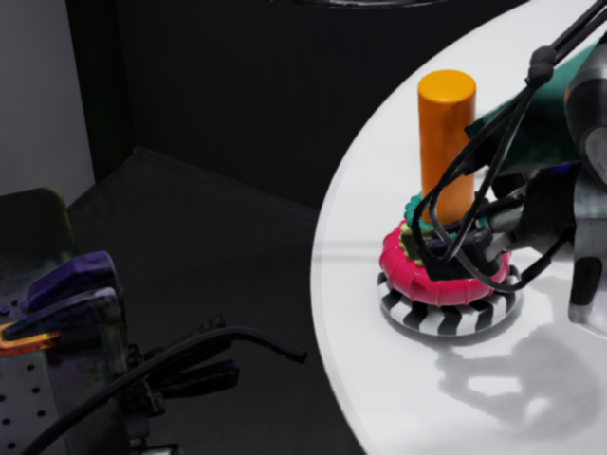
How much distance separates the camera from the surface at <311, 227>?
A. 5 feet B. 10 feet C. 1 foot D. 3 feet
B
What is the depth value of the surface at <27, 195>?
A. 11 feet B. 22 feet C. 5 feet
C
depth from camera for the surface at <362, 204>
A. 8 feet B. 3 feet C. 5 feet D. 2 feet
C
What distance separates the surface at <441, 15> from the camera?
A. 17 feet B. 9 feet
B
What distance is the surface at <5, 244> from the camera at?
A. 3 feet B. 5 feet
B
Which one is less deep in the scene, the surface at <100, 440> or the surface at <229, 45>?
A. the surface at <229, 45> B. the surface at <100, 440>
B
Can you estimate how far the surface at <229, 45> is from the surface at <27, 195>?
A. 5 feet B. 3 feet C. 9 feet
A
